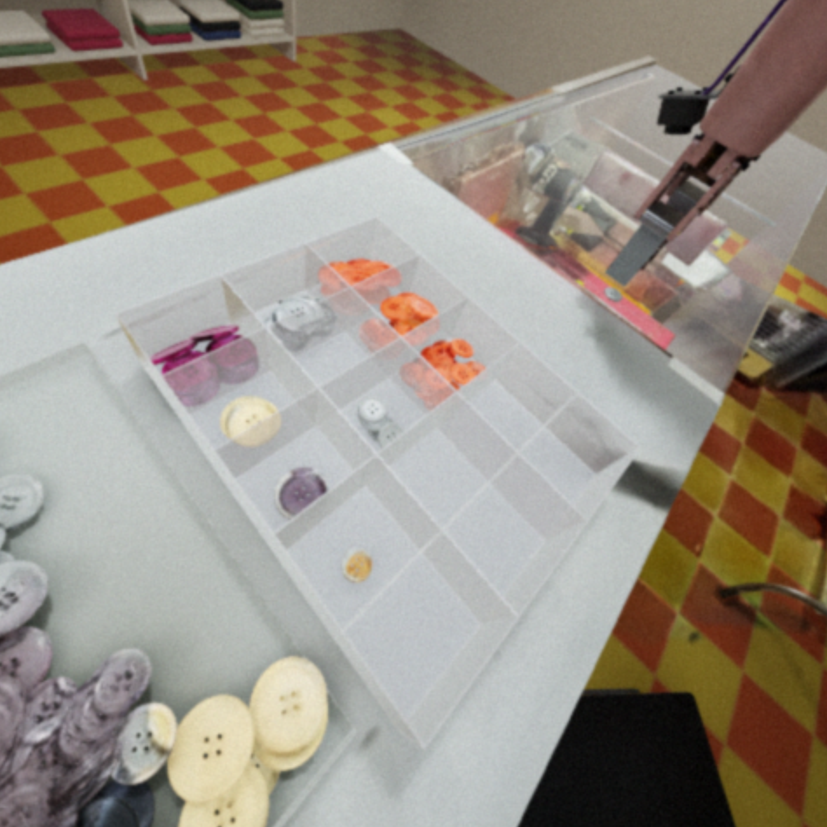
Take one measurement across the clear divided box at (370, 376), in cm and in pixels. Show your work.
Physical span ≈ 24.7 cm
Edge pixels: (282, 250), (529, 603)
Span in the image = √((529 − 282)² + (603 − 250)²) = 431 px
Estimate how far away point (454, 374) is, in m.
0.275
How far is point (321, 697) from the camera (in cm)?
16.6
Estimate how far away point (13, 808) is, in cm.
13.3
